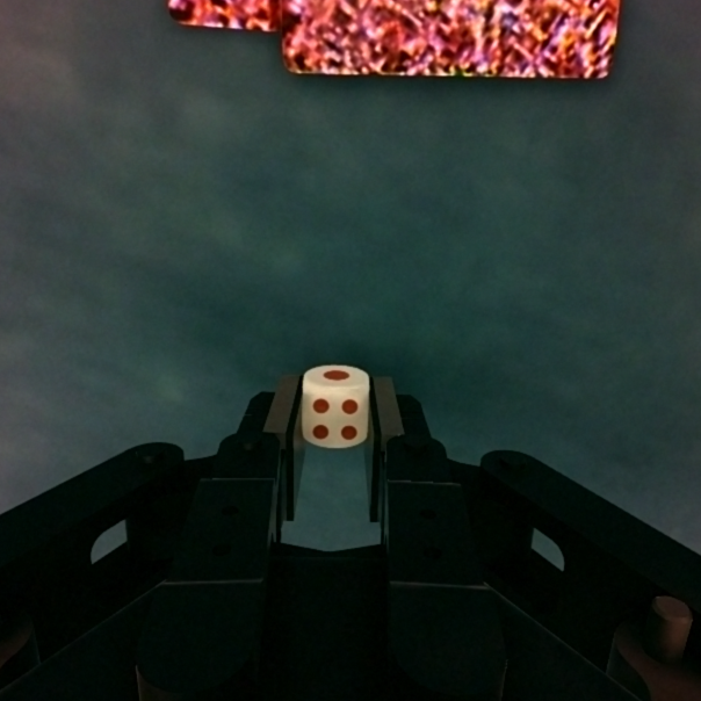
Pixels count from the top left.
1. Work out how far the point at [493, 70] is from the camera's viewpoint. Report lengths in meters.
0.156 m.
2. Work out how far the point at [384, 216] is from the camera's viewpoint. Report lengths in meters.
0.172 m.
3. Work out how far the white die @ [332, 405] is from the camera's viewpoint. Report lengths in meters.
0.145 m.
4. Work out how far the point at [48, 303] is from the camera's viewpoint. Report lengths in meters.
0.179 m.
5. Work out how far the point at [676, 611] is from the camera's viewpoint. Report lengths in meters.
0.078 m.
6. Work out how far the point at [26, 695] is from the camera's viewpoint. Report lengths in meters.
0.064 m.
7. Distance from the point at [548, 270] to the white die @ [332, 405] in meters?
0.081 m.
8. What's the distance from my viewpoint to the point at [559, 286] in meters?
0.179 m.
